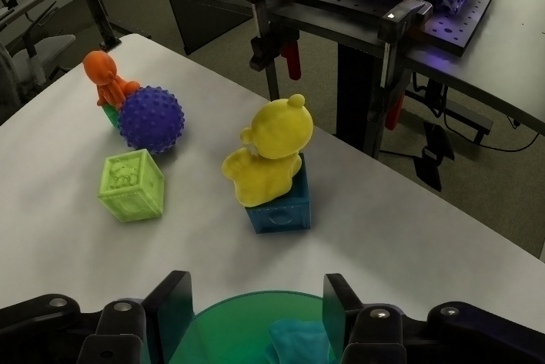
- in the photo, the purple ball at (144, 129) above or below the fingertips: above
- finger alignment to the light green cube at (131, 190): 13.1 cm to the left and 2.7 cm up
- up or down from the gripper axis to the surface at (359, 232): down
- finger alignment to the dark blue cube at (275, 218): 1.0 cm to the right and 0.7 cm up
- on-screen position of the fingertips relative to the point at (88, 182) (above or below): below
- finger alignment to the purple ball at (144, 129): 13.5 cm to the left and 9.3 cm up
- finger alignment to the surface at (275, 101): 1.0 cm to the right and 9.8 cm up
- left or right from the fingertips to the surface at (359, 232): right
